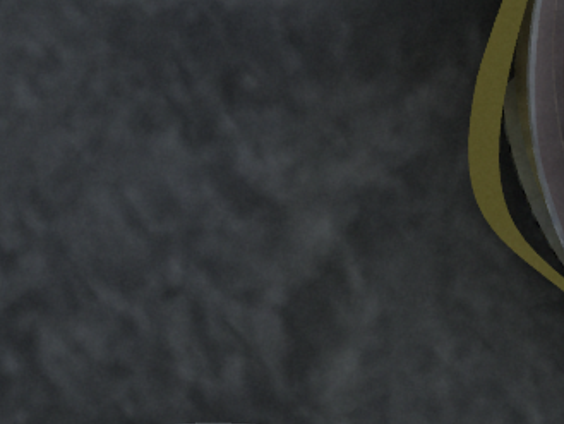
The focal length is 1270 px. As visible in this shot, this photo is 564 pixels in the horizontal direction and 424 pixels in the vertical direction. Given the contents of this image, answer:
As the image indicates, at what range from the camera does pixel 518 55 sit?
0.562 feet

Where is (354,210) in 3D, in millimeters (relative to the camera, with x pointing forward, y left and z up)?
(174, -10, 0)

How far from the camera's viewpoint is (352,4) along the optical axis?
16.5 centimetres

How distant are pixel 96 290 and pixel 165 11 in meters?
0.039

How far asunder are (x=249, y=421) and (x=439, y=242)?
0.036 meters

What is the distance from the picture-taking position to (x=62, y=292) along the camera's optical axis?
0.172 metres

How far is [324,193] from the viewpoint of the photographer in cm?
17.3

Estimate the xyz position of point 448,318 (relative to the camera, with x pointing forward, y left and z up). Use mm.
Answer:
(178, -23, -15)

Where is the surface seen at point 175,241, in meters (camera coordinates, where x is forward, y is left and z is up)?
(0.172, 0.014, -0.004)

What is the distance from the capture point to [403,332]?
6.96 inches

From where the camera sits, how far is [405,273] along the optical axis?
0.176 meters

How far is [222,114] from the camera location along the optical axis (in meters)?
0.170

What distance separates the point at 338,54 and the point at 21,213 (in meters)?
0.048

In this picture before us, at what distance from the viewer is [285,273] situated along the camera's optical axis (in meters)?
0.173

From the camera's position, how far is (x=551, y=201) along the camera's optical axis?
0.508ft

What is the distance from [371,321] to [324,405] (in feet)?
0.043

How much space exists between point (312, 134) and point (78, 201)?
3.3 centimetres
